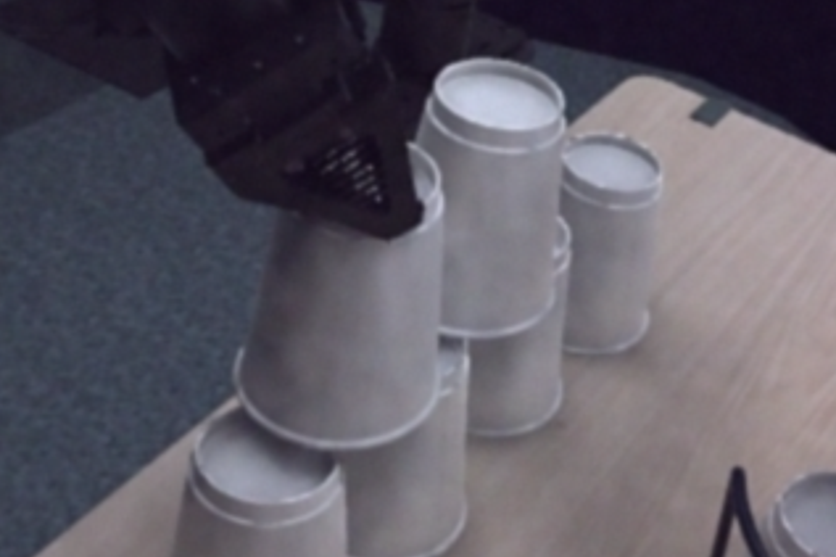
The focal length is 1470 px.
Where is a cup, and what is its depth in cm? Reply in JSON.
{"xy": [333, 360], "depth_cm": 58.2}
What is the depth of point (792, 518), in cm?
63.0
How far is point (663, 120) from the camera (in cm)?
111.8
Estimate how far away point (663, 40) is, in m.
2.512
